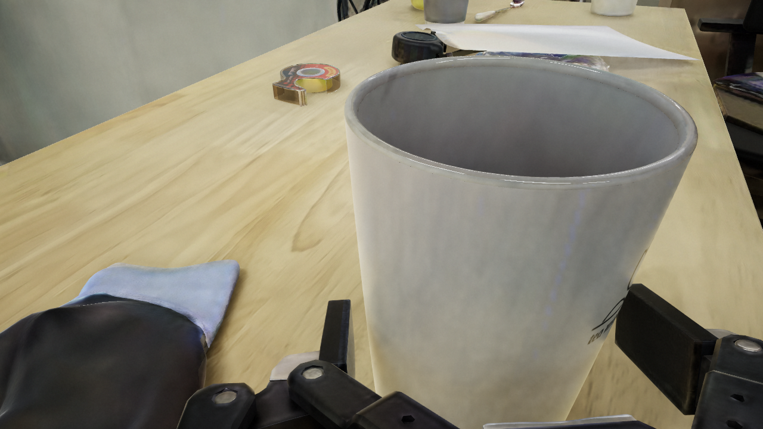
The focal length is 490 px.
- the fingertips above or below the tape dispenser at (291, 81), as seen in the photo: below
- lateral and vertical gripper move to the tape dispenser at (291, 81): 11 cm to the left, 7 cm up
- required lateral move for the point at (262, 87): left
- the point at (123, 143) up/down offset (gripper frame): 2 cm up
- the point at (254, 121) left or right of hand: left
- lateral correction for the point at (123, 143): left
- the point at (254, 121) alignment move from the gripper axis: 14 cm to the left, 4 cm up
